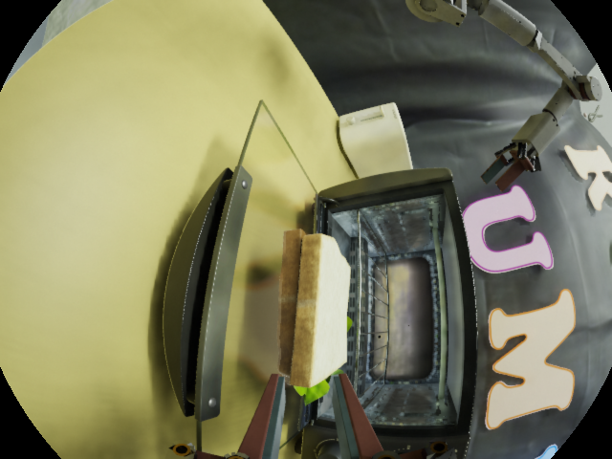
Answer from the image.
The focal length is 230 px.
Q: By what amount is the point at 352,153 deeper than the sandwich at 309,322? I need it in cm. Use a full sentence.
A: Along the optical axis, the point at 352,153 is offset behind the sandwich at 309,322 by 39.3 centimetres.
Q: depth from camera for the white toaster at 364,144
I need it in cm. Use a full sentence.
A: Measured from the camera, the white toaster at 364,144 is 51.4 centimetres away.
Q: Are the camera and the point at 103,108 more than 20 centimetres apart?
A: No.
